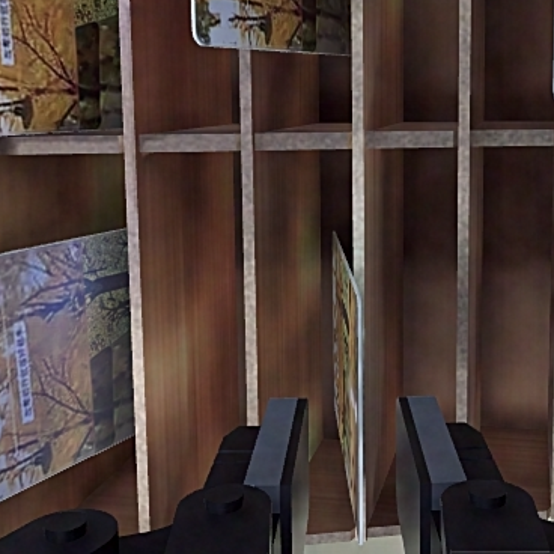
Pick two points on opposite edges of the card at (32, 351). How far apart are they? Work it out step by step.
True size ~ 5.4 cm
Opposite edges: (24, 248), (43, 479)
Size in the image = sqrt((43 - 24)**2 + (479 - 248)**2) = 232 px
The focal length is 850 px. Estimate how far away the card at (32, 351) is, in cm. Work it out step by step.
Depth = focal length * true size / size in the image = 850 * 5.4 / 232 = 19.8 cm
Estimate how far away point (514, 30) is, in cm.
25.7
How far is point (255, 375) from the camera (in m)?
0.198
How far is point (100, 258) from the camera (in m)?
0.207
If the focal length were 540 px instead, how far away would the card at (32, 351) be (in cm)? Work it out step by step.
Depth = focal length * true size / size in the image = 540 * 5.4 / 232 = 12.6 cm
